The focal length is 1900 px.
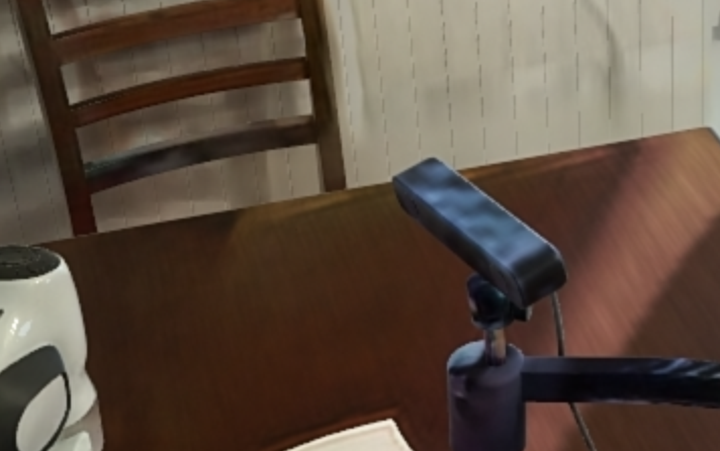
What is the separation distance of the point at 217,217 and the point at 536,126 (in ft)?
2.84

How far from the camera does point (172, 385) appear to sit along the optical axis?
6.262ft

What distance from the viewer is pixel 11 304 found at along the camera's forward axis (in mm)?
1342

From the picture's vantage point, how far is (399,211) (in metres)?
2.17

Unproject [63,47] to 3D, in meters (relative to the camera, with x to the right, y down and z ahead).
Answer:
(-0.394, -0.236, 2.555)

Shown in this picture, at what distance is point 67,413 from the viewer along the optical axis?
4.498 ft

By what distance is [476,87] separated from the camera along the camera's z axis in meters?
2.88

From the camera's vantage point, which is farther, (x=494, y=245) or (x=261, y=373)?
(x=261, y=373)

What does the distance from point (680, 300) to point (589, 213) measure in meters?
0.21

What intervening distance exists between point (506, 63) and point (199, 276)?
3.038 feet

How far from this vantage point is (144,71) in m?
2.76

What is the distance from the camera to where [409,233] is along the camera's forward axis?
83.66 inches

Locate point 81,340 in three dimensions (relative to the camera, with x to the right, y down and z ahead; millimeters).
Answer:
(-204, 85, 1405)

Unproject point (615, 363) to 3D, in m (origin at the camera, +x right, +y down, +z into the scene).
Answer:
(0.165, 0.089, 1.219)

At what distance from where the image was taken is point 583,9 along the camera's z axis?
284.8cm

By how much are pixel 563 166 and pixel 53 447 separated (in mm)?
966

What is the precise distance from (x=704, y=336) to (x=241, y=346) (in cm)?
47.3

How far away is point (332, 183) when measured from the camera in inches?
107.32

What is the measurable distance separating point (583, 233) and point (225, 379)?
447 millimetres
